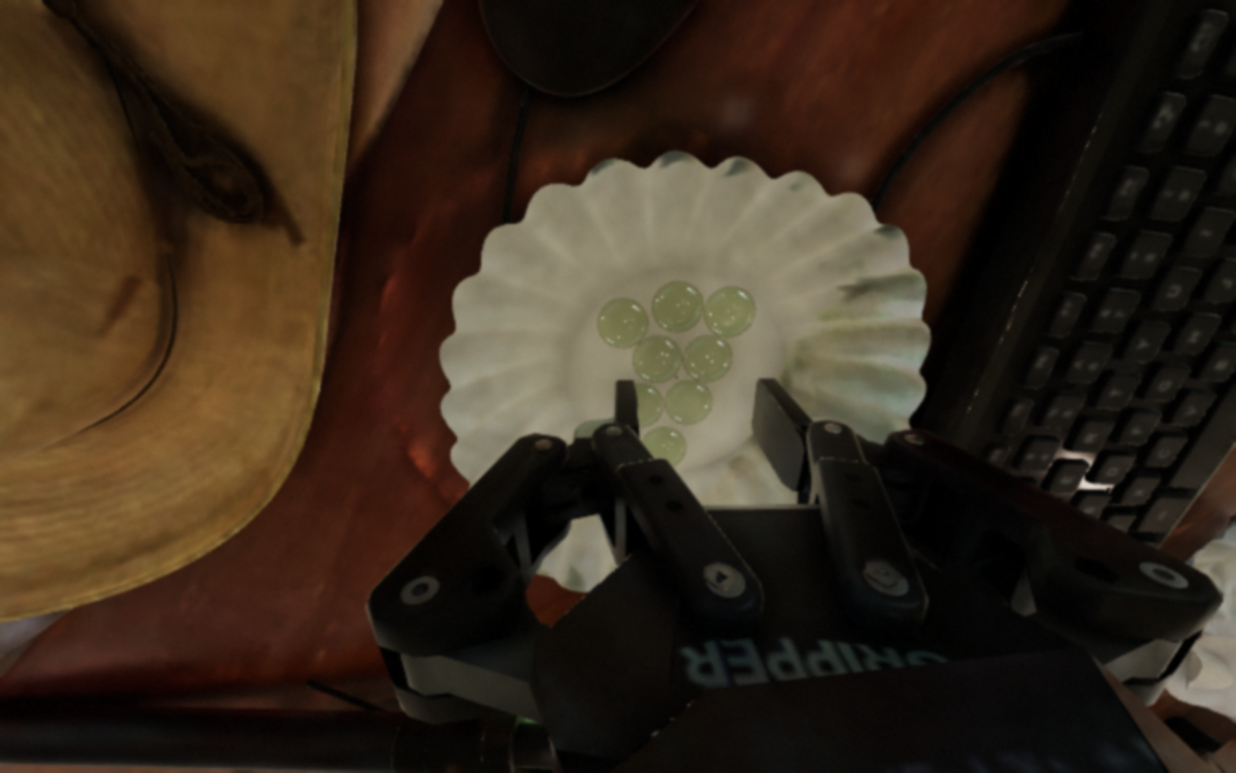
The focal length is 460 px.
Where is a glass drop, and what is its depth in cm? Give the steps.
Location: (659, 367)
Opposite edges: (639, 376), (674, 342)
Size in pixels = sqrt((674 - 639)^2 + (376 - 342)^2) = 49 px
Actual size: about 1.9 cm
Depth = focal length * actual size / size in pixels = 460 * 1.9 / 49 = 17.8 cm
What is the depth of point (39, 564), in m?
0.17
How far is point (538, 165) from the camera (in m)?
0.16
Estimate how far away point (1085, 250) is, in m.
0.15
